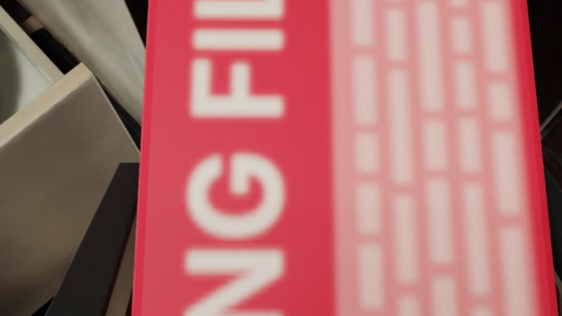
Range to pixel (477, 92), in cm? 7.8 cm.
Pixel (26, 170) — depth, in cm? 66.7 cm.
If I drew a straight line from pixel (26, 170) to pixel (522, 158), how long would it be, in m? 0.646 m.
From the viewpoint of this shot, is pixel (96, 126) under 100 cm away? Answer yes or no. Yes.
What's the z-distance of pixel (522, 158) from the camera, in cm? 7.6 cm.
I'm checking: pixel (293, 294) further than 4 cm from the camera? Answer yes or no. Yes.
